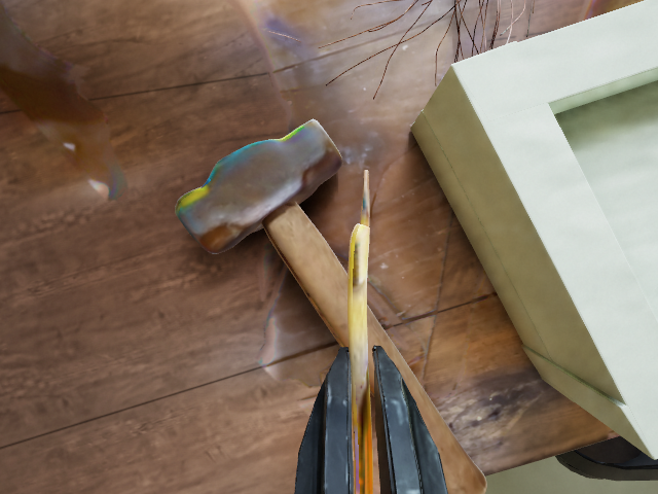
The distance from the camera to the sledge hammer at [272, 191] is 0.163 m.
Compared with the fingertips, the sledge hammer at [272, 191] sits off to the side by 0.047 m left.
